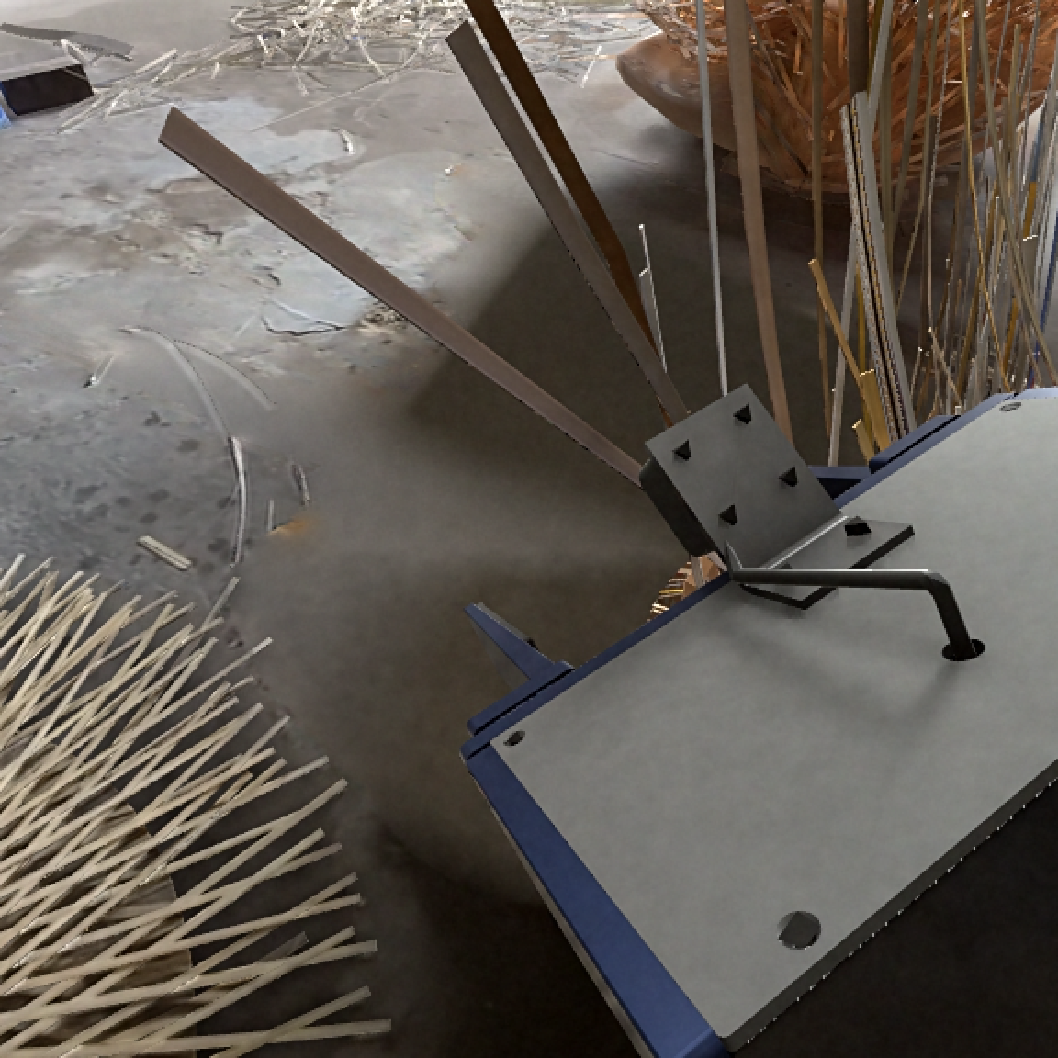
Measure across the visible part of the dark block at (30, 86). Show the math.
Physical size ≈ 14.6 cm
Endpoints: (1, 94), (86, 74)
Size in the image = √((86 − 1)² + (94 − 74)²) = 87 px
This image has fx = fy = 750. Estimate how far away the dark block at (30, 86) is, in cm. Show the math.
Depth = focal length × physical size / size in the image = 750 × 14.6 / 87 = 125.9 cm
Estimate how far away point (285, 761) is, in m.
0.452
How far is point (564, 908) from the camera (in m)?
0.095
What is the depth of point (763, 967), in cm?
7.5
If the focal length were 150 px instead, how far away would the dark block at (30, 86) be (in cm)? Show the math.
Depth = focal length × physical size / size in the image = 150 × 14.6 / 87 = 25.2 cm
